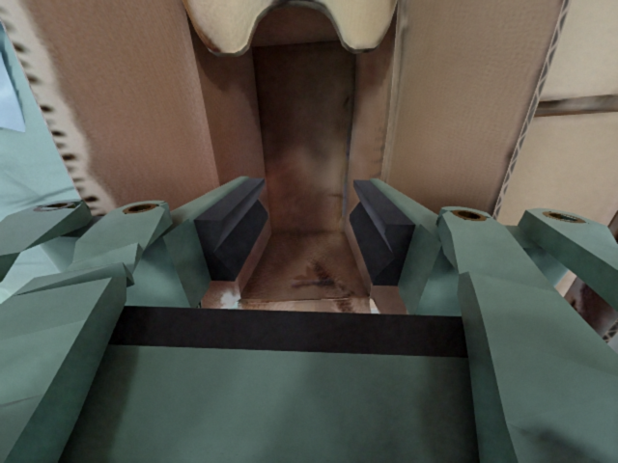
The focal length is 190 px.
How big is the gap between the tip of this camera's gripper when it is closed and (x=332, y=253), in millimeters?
131

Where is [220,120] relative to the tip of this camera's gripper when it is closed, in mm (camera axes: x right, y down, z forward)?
(-58, -57, 28)

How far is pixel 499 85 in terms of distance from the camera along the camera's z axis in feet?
0.21

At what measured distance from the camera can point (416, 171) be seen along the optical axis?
100mm

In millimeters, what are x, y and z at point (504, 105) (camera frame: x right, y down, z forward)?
(66, -42, 65)

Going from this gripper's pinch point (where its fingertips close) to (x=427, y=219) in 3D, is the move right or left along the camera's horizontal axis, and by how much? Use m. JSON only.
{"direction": "right", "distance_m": 0.031}

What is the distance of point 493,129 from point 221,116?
0.475 feet

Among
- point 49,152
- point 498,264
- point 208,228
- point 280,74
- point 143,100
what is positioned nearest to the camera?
point 498,264

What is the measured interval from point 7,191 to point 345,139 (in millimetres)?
461

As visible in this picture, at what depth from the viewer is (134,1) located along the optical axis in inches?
3.04

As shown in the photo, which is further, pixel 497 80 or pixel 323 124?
pixel 323 124

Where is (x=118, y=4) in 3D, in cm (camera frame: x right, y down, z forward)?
(-7.2, -8.6, 7.3)

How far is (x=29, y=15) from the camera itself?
0.192 ft

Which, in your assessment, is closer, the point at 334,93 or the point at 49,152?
the point at 334,93

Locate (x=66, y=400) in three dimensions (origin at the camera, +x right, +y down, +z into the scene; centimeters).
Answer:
(-1.8, 1.3, 1.4)

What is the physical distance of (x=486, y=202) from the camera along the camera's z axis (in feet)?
0.24

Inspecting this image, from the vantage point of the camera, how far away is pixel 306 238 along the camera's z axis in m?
0.26

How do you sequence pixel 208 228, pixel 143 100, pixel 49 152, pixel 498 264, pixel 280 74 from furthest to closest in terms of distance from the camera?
pixel 49 152, pixel 280 74, pixel 143 100, pixel 208 228, pixel 498 264

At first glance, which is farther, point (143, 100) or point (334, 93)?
point (334, 93)

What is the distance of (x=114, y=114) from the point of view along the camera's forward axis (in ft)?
0.25

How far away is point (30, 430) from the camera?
12 mm

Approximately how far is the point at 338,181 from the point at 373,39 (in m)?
0.16

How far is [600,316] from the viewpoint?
0.372 feet

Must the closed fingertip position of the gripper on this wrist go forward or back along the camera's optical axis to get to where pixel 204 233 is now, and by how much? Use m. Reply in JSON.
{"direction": "back", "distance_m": 0.047}

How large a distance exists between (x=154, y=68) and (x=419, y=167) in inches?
5.14

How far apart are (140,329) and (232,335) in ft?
0.04

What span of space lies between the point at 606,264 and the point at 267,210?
25.3cm
